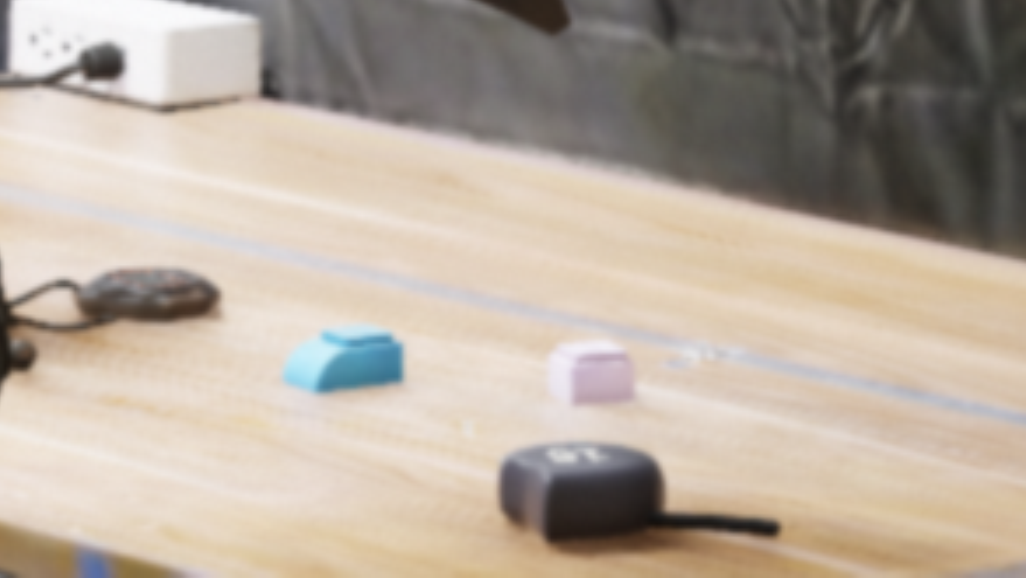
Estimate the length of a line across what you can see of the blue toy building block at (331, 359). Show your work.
Actual size: about 5.4 cm
Opposite edges: (288, 359), (401, 359)
Apparent size = 401 - 288 = 113 px
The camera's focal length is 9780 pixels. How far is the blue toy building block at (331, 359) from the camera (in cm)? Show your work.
Distance from the camera = focal length * actual size / apparent size = 9780 * 5.4 / 113 = 467.4 cm
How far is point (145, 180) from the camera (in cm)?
512.3
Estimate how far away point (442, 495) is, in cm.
437.2
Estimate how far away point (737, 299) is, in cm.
479.2
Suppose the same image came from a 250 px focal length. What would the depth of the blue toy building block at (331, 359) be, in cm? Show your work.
Distance from the camera = focal length * actual size / apparent size = 250 * 5.4 / 113 = 11.9 cm
